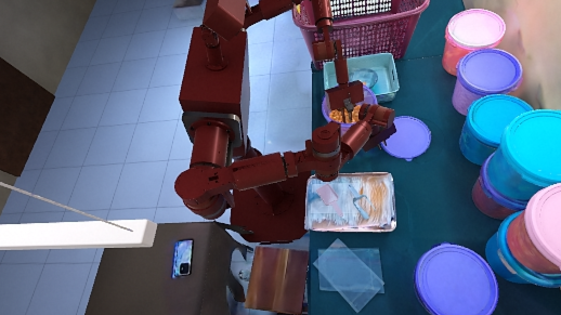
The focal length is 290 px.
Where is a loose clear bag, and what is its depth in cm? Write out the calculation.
Location: (344, 275)
Opposite edges: (324, 252), (371, 298)
Size in pixels = √((371 − 324)² + (298 − 252)²) = 66 px
Physical size ≈ 22.3 cm
Depth = focal length × physical size ÷ size in pixels = 290 × 22.3 ÷ 66 = 98.0 cm
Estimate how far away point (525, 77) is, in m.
1.169
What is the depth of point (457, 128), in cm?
121.7
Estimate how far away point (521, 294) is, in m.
0.934
